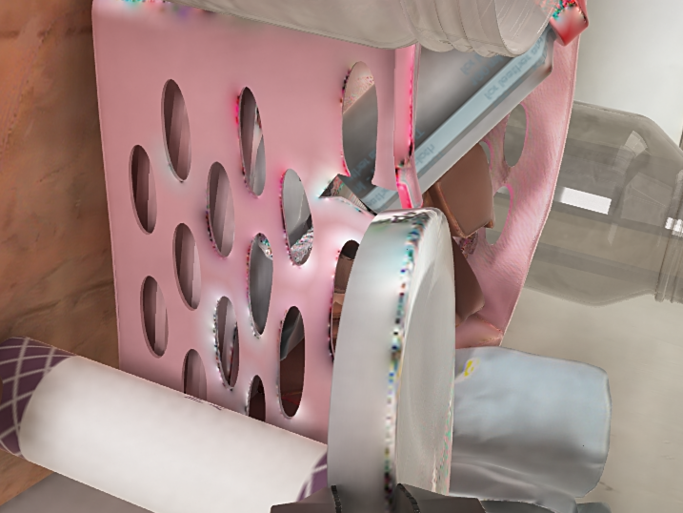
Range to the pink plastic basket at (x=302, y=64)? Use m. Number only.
0.358

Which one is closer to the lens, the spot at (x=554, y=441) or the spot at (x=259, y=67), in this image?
spot at (x=259, y=67)

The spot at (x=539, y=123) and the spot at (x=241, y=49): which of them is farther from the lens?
spot at (x=539, y=123)

